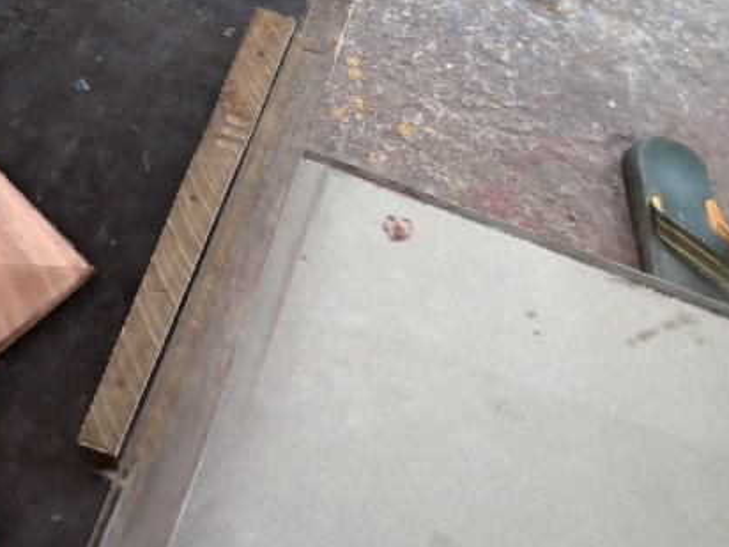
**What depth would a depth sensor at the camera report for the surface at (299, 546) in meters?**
0.329 m

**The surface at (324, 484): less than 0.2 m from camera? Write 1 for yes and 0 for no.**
0

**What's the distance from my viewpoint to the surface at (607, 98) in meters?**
0.762 m

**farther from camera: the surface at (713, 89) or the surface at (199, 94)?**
The surface at (713, 89)

